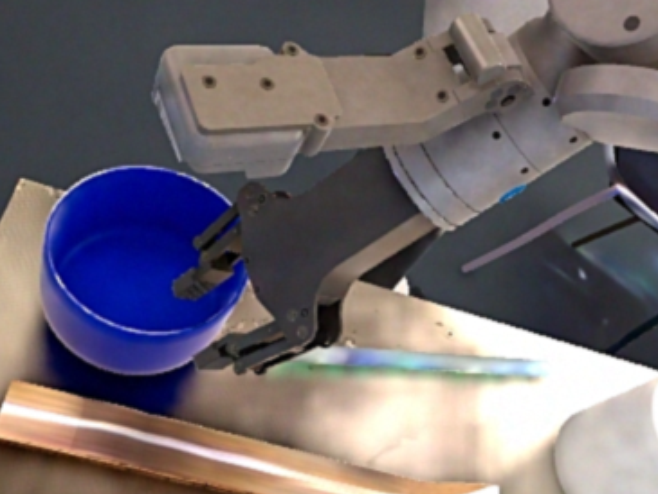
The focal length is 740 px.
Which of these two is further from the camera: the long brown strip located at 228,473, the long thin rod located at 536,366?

long thin rod

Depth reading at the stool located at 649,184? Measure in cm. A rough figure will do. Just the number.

138

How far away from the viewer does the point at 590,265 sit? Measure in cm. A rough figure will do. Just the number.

199

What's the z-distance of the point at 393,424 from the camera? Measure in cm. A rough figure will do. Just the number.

51

